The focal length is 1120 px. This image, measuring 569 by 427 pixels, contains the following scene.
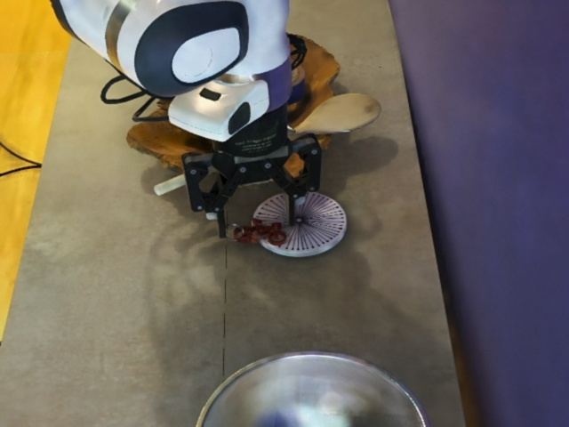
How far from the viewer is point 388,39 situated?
151.6cm

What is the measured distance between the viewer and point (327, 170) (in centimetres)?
130.5

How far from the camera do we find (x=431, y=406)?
1036 mm

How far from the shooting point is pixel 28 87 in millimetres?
2793

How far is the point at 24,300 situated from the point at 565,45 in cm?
66.9

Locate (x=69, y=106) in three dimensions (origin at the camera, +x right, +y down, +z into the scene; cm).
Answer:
(-27.1, -13.5, 141.7)

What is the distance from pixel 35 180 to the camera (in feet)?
8.246

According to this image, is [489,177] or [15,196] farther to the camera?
[15,196]

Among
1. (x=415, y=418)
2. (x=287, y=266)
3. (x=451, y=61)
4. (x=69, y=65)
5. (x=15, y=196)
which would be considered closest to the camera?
(x=415, y=418)

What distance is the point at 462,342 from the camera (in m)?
1.138

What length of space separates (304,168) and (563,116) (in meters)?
0.495

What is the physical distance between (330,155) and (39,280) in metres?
0.373

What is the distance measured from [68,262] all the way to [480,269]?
446 mm

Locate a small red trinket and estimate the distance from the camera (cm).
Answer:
[250,237], 120.2 cm

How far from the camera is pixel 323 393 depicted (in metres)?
1.003

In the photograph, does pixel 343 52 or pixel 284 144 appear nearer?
pixel 284 144

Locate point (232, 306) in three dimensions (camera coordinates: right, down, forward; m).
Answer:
(-0.053, 0.095, 1.141)

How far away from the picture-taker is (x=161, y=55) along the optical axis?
0.936 meters

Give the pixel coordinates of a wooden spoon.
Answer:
[351, 115]
